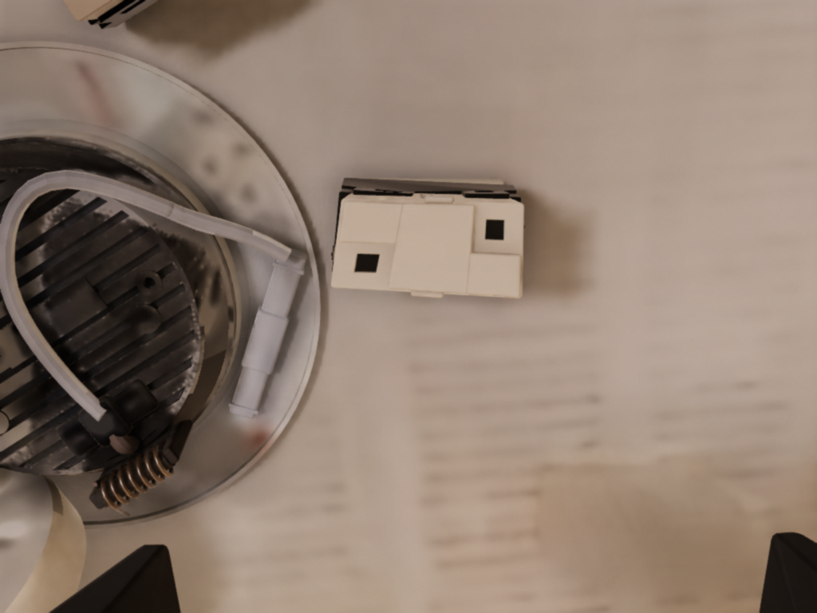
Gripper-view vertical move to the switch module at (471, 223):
Up
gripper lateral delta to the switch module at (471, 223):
Right by 0.4 cm
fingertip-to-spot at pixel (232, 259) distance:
12.5 cm
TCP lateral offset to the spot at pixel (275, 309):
Left by 4.0 cm
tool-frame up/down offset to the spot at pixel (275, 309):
Down by 2.0 cm
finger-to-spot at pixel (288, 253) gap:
11.4 cm
